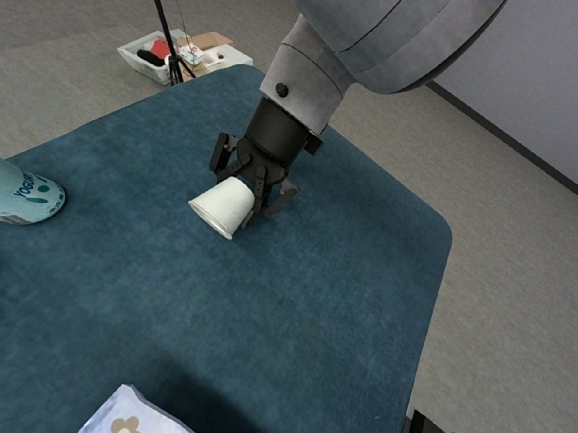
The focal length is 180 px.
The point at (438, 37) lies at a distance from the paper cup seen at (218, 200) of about 22.5 centimetres.
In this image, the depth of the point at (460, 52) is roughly 10.7 centimetres.
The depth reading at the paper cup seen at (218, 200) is 22.2 centimetres.
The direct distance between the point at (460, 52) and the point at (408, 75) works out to 2.7 centimetres.
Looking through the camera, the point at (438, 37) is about 9.8 centimetres away.
